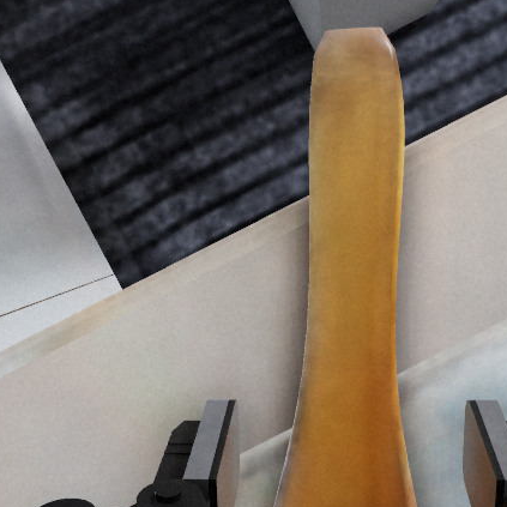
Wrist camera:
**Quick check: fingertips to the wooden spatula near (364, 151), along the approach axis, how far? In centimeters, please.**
2.6

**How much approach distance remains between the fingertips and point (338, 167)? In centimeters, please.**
2.5

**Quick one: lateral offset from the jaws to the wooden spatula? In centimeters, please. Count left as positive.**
-0.3

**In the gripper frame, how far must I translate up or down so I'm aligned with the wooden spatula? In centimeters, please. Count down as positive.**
-6.4

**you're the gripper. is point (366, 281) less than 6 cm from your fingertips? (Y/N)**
Y.

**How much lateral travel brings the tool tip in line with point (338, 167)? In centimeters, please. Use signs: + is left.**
+0.3

